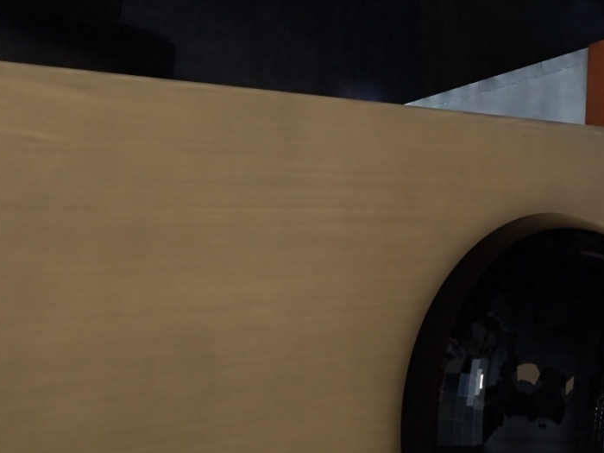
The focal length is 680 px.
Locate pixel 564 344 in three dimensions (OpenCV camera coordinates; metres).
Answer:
(0.108, 0.048, 0.278)

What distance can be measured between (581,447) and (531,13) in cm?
148.4

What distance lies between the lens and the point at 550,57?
1601 mm

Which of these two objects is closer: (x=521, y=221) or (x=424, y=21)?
(x=521, y=221)

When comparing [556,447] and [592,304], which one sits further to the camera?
[592,304]

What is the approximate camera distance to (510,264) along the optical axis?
30.1 cm

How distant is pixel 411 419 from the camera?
28.9 centimetres

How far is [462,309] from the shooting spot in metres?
0.29

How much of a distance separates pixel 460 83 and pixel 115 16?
757 millimetres

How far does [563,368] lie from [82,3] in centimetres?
88.8

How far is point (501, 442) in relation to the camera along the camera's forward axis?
0.27 metres

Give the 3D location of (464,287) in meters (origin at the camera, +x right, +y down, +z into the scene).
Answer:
(0.072, 0.027, 0.301)

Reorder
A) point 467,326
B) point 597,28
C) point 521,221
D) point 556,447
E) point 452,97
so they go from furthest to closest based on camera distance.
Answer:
point 597,28
point 452,97
point 521,221
point 467,326
point 556,447

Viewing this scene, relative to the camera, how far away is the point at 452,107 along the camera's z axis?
3.402ft

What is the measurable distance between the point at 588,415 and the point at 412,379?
0.07 m

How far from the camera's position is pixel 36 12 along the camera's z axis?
943 mm

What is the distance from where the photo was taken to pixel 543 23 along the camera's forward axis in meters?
1.59

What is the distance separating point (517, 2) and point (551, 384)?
1450mm

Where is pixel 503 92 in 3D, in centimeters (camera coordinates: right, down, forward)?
(27.9, -18.5, 95.1)

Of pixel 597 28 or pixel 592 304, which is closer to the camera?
pixel 592 304

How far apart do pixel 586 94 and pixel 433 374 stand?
2.129 ft

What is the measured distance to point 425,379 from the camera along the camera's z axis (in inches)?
11.35

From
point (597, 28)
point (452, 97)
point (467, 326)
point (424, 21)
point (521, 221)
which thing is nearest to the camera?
point (467, 326)
